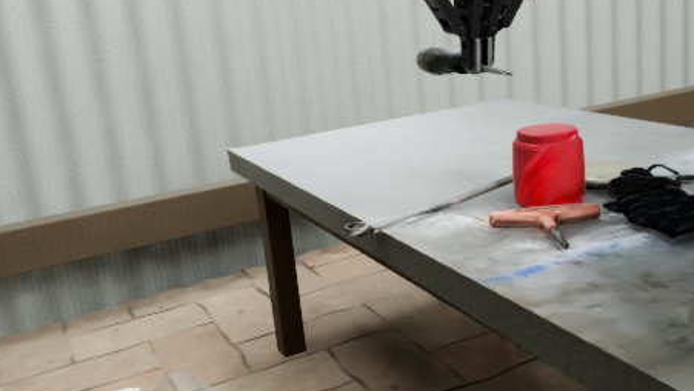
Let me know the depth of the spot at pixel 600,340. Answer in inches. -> 18.8
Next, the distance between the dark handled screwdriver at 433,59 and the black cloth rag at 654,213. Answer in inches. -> 13.2
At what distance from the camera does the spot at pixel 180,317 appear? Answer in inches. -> 55.2
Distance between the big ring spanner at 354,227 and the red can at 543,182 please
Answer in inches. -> 7.1
